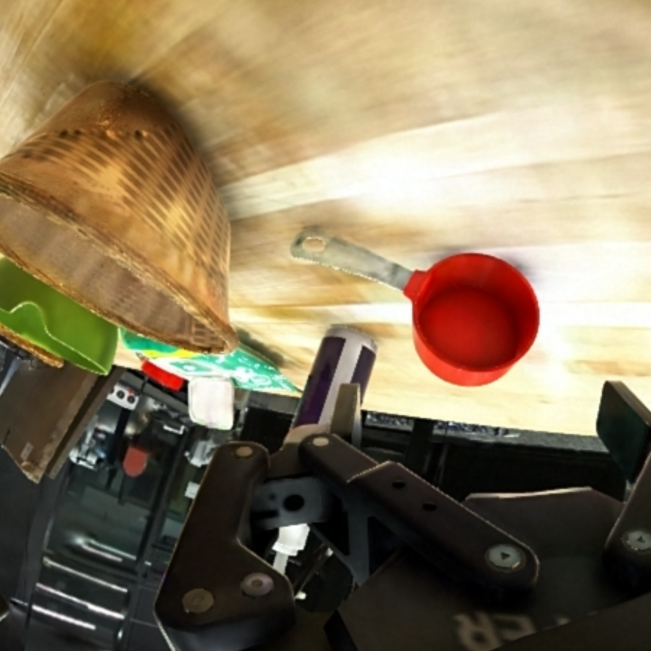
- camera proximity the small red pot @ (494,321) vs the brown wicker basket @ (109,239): The brown wicker basket.
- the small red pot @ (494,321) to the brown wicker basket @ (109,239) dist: 7.5 inches.
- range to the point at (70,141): 6.4 inches.
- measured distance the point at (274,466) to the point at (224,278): 6.6 inches.
